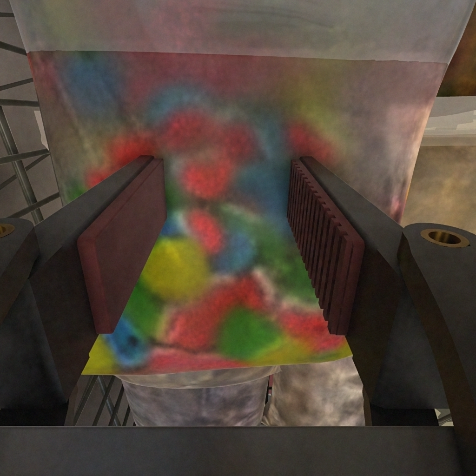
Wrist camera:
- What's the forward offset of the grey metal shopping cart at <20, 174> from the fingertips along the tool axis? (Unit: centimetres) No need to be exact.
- Close to 6 centimetres.
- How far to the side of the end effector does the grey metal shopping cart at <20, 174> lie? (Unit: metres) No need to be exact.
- Maybe 0.11 metres to the left.
